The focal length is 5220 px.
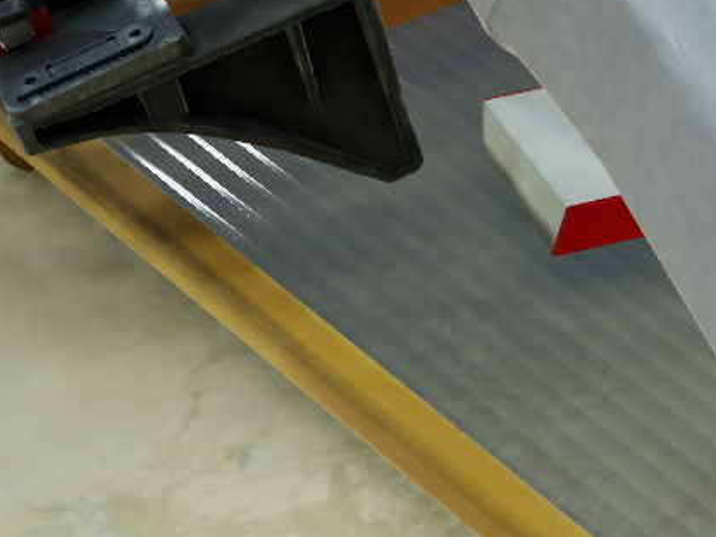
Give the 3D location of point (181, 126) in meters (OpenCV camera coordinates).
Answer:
(-0.046, -0.037, 1.375)

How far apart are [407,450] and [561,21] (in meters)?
0.262

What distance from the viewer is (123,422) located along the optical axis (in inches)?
55.20

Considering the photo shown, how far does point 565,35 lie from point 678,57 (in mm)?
35

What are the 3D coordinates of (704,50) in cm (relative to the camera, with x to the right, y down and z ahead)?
(7.1, -4.5, 106.9)

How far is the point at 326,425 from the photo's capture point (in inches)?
55.20

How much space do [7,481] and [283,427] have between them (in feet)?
0.256

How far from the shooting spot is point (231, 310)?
140.3 cm

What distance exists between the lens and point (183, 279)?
1.424 meters

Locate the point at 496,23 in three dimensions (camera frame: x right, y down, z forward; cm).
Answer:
(3.0, -5.2, 111.4)

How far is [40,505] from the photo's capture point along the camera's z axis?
136.4 centimetres

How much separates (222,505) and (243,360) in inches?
3.04

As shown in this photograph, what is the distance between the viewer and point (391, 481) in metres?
1.377

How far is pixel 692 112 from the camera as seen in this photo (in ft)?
3.502

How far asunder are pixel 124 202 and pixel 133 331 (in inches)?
1.42

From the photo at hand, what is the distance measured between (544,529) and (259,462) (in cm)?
11.4

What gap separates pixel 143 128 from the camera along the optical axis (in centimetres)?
136.9

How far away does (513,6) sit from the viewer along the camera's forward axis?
1106 mm
